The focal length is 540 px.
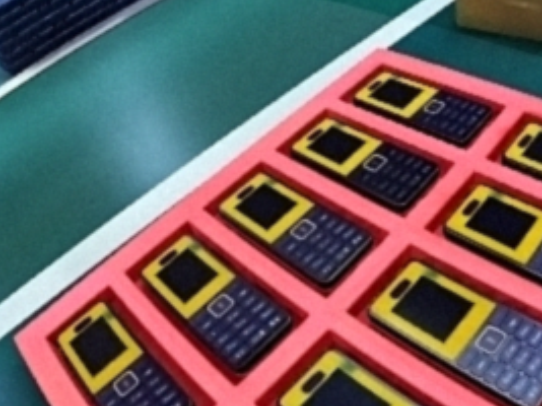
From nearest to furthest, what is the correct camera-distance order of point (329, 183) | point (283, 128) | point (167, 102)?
point (329, 183) → point (283, 128) → point (167, 102)

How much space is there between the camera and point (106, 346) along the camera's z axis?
0.34 meters

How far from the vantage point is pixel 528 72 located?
453 millimetres

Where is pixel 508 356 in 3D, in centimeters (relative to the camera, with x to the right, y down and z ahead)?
(12.1, 8.4, 26.0)

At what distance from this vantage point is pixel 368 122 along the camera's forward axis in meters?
0.42

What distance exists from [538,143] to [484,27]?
215mm

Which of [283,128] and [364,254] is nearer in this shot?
[364,254]

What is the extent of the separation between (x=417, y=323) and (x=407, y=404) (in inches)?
1.93

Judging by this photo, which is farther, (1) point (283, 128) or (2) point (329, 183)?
(1) point (283, 128)

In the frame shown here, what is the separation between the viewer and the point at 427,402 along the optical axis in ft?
0.89

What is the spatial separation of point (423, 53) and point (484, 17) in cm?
7.7

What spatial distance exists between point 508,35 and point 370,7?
0.18 m

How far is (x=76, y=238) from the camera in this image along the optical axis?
1.533 feet

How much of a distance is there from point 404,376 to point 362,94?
0.26 metres

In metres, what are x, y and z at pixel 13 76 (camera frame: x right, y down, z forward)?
(-0.399, -0.177, 0.756)

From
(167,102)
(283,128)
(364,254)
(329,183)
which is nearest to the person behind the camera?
(364,254)

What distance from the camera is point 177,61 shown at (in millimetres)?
643

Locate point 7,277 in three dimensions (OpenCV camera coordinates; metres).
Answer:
(-0.239, 0.073, 0.456)

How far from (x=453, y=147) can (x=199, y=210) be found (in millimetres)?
191

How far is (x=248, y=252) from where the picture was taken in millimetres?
362

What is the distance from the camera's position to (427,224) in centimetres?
33.7

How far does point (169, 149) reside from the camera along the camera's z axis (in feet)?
1.71
